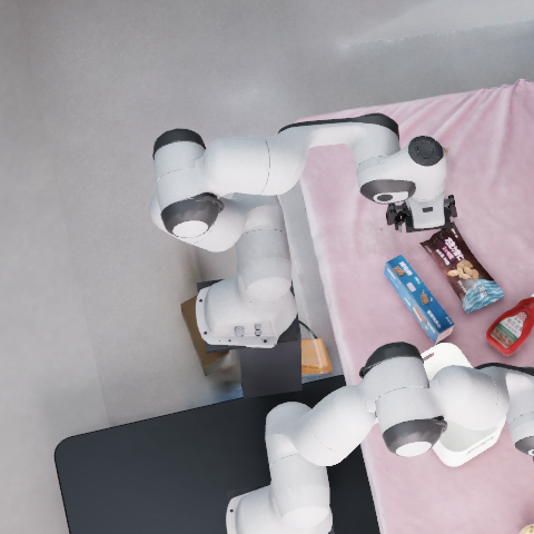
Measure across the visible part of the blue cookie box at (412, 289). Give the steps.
Real span ~ 21.6 cm
Edges: (390, 259), (446, 336)
Apparent span = sqrt((446 - 390)**2 + (336 - 259)**2) = 95 px
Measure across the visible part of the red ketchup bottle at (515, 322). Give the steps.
Real span ~ 7.3 cm
Edges: (505, 312), (528, 335)
Apparent span = sqrt((528 - 505)**2 + (335 - 312)**2) = 33 px
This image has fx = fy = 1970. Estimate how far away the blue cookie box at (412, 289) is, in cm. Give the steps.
Depth = focal length * real span / apparent span = 1970 * 21.6 / 95 = 447.9 cm
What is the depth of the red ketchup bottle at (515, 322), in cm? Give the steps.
Depth = focal length * real span / apparent span = 1970 * 7.3 / 33 = 435.8 cm
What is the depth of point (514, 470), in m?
4.263
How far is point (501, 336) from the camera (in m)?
4.352
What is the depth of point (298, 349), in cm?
445.2
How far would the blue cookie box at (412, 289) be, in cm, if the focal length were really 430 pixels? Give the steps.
Depth = focal length * real span / apparent span = 430 * 21.6 / 95 = 97.8 cm
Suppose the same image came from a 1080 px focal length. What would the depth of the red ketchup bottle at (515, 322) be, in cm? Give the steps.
Depth = focal length * real span / apparent span = 1080 * 7.3 / 33 = 238.9 cm
